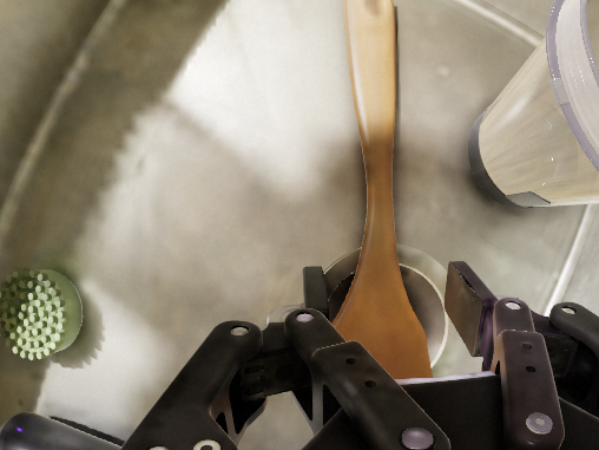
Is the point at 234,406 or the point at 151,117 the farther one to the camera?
the point at 151,117

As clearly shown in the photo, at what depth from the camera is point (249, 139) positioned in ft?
0.899

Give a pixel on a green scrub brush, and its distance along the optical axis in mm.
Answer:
(37, 295), 244 mm

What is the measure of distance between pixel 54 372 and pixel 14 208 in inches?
4.99

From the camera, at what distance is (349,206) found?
26.9 cm

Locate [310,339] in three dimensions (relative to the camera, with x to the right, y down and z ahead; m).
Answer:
(0.003, 0.029, 0.108)

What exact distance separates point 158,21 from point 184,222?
152 millimetres

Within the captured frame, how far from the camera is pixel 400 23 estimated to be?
10.85 inches

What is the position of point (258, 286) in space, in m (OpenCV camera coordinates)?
(-0.025, 0.038, 0.267)

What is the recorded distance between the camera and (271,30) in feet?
0.916

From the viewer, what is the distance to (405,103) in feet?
0.891

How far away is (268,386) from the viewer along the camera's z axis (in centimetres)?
11.5

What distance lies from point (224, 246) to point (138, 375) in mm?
107

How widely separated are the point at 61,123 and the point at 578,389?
0.338 m

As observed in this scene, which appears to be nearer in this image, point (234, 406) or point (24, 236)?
point (234, 406)

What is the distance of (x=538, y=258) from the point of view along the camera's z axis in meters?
0.260

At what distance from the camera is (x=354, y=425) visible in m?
0.080

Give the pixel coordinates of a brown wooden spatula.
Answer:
(375, 300)

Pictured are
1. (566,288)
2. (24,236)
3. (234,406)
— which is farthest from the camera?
(24,236)
